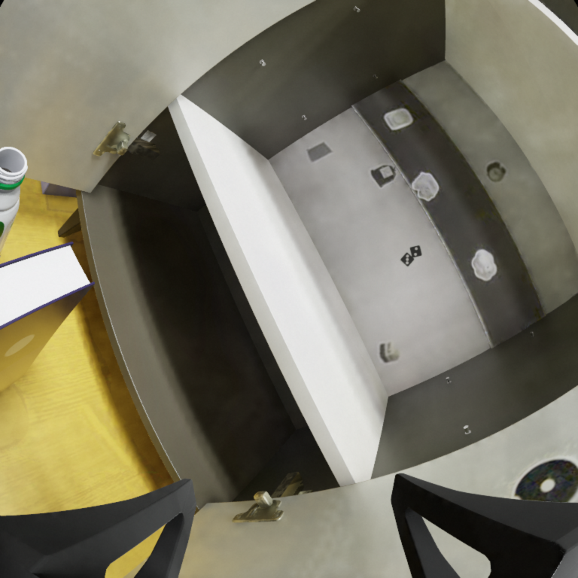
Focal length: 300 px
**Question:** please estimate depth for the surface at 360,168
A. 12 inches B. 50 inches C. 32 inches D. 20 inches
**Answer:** D

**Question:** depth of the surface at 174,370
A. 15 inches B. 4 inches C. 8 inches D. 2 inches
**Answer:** A

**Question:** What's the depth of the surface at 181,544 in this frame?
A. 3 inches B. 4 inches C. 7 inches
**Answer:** A

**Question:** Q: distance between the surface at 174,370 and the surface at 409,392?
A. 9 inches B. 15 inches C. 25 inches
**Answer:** B

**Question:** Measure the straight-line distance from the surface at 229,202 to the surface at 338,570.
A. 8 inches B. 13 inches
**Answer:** B

